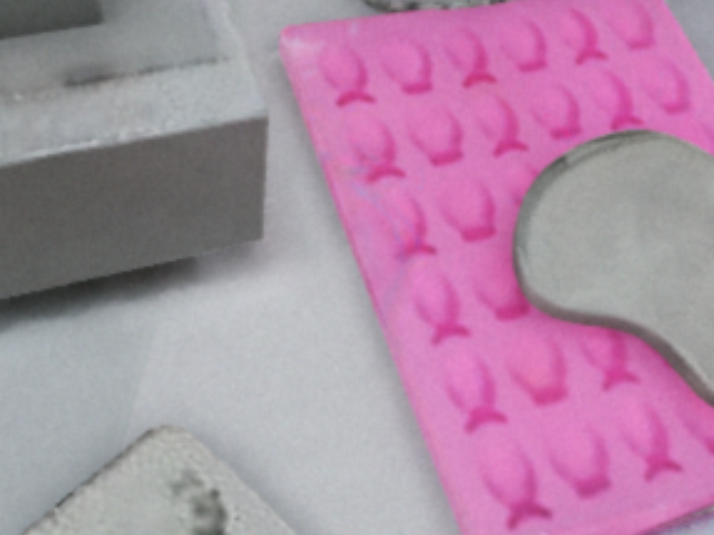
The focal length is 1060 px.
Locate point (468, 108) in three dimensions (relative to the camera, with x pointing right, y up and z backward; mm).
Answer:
(37, 52, -352)

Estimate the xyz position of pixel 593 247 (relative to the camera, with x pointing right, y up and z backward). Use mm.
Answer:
(71, 6, -315)

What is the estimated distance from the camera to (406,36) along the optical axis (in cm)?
36.4

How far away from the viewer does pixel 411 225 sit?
0.326 m

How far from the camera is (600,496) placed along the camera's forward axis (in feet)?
0.935

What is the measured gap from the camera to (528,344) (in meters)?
0.308

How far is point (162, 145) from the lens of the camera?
25.1cm

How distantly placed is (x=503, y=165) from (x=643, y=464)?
107 millimetres

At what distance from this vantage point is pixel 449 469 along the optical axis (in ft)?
0.936

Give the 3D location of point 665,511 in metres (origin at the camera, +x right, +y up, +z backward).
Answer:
(0.085, -0.067, -0.285)

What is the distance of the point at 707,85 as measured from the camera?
36.8 cm

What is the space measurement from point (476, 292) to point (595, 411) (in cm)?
5.0

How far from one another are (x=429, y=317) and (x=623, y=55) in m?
0.129

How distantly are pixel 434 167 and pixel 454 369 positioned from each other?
0.071 meters

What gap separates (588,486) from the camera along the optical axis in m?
0.286

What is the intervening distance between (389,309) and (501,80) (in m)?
0.098

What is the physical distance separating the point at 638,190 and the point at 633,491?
96 millimetres

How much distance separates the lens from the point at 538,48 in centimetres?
36.8
